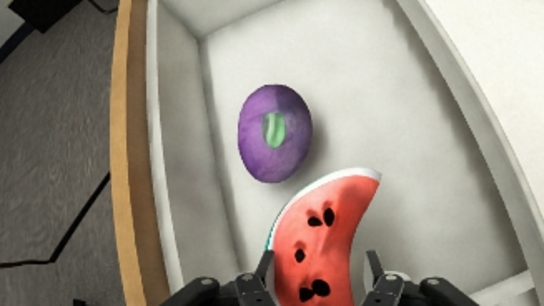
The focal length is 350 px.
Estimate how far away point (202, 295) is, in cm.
13.5
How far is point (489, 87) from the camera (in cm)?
13.3
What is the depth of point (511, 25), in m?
0.138
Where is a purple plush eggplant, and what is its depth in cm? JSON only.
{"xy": [283, 132], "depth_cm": 25.8}
